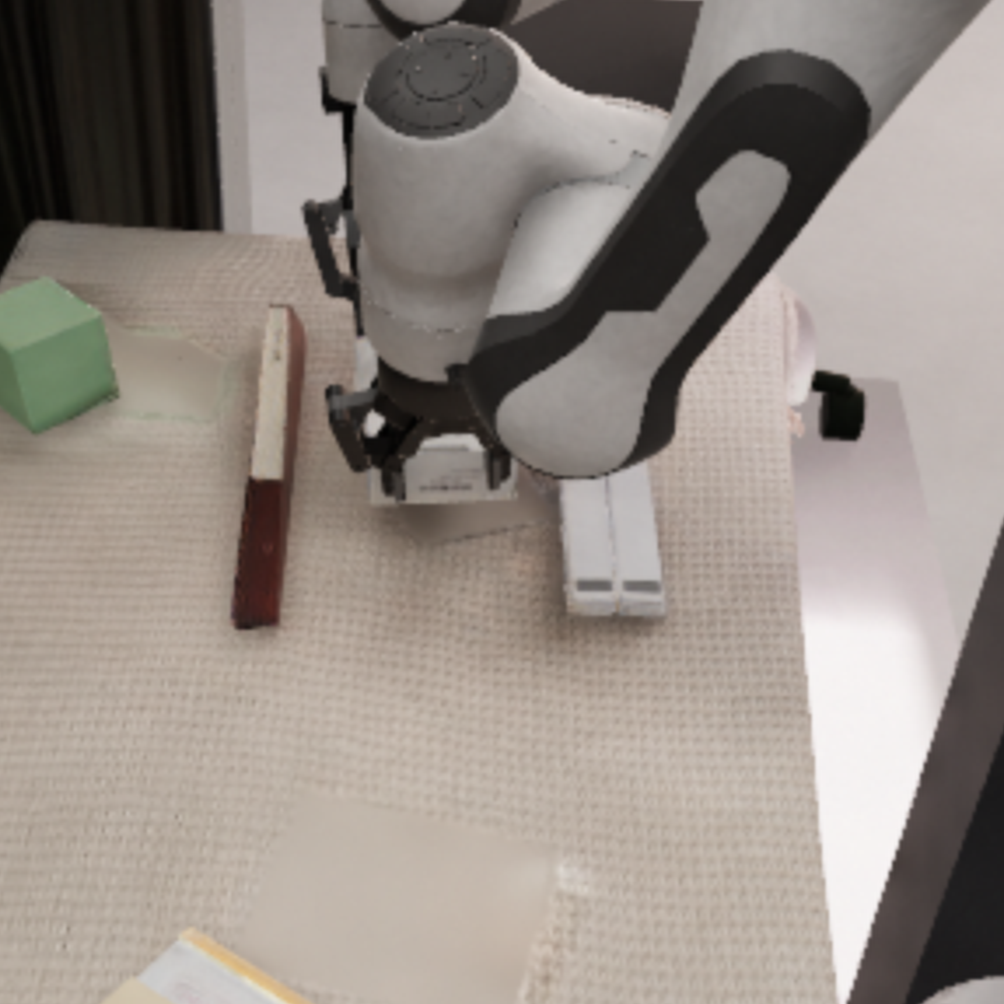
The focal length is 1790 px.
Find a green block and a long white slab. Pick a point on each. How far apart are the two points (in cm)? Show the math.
Green block: at (43, 376), depth ≈ 119.2 cm
Long white slab: at (617, 578), depth ≈ 111.0 cm
Difference in the image plane ≈ 40.1 cm
Depth difference = 119.2 - 111.0 = 8.2 cm
Straight-line distance = √(difference in the image plane² + depth difference²) = √(40.1² + 8.2²) = 40.9 cm
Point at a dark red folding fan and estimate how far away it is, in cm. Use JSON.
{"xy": [253, 596], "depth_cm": 109.6}
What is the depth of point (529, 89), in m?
0.80
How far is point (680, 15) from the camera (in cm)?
229.8
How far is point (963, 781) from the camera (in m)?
1.24
